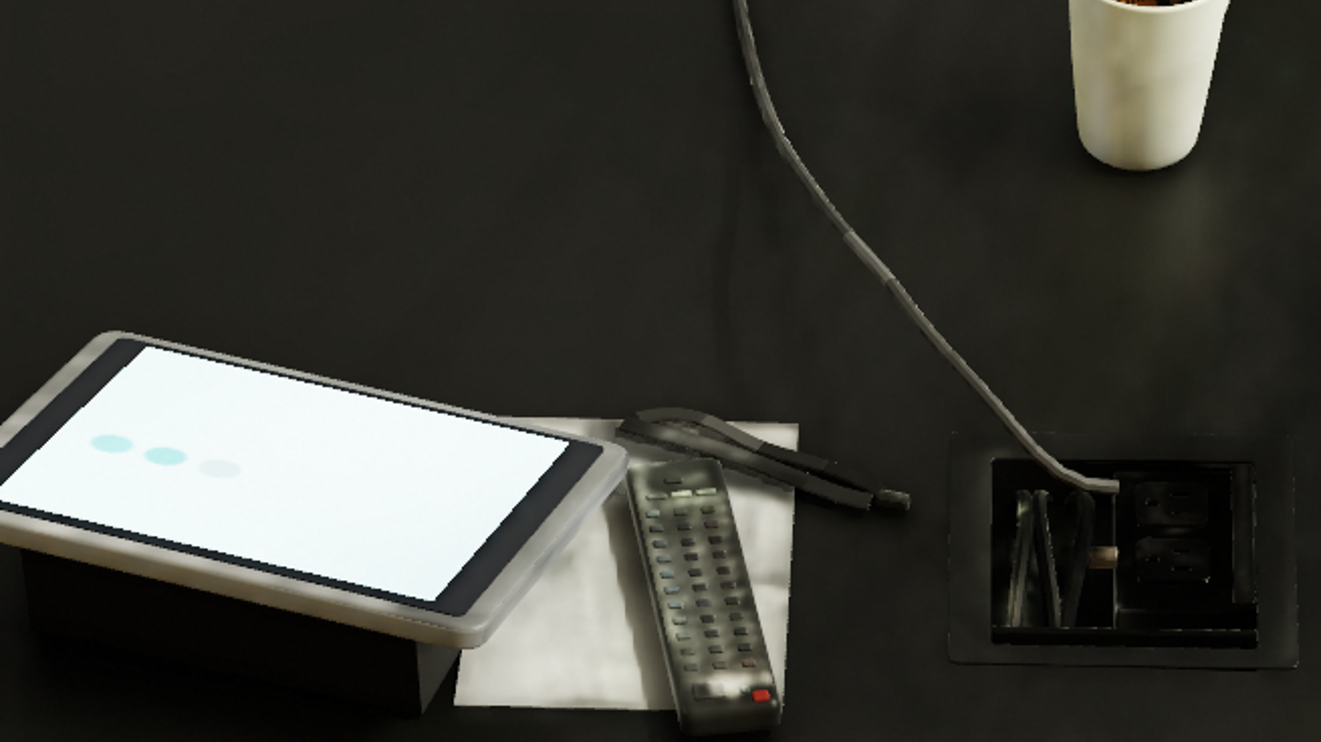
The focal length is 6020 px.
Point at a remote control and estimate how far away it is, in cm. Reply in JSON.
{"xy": [672, 503], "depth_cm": 274.7}
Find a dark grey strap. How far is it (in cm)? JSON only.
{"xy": [882, 497], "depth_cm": 277.5}
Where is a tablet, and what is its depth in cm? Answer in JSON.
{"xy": [136, 474], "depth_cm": 267.8}
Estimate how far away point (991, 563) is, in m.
2.791
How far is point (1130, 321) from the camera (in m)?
2.898
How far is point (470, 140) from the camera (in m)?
2.999
